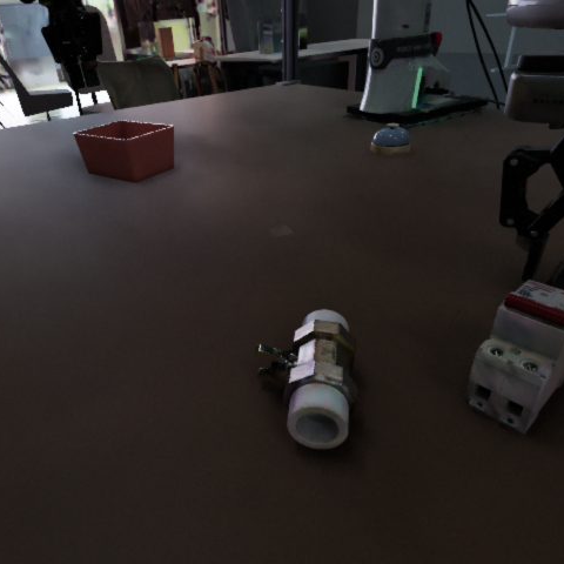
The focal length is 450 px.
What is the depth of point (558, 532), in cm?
21.0
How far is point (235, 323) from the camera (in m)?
0.373
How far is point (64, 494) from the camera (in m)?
0.248
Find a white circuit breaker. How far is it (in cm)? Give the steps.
Location: (524, 331)
Edge pixels: (495, 419), (559, 289)
Span in the image = sqrt((559 - 495)**2 + (419 - 289)**2) = 145 px
True span ~ 8.5 cm
Distance from the camera = focal length * true span / span in the image = 450 * 8.5 / 145 = 26.4 cm
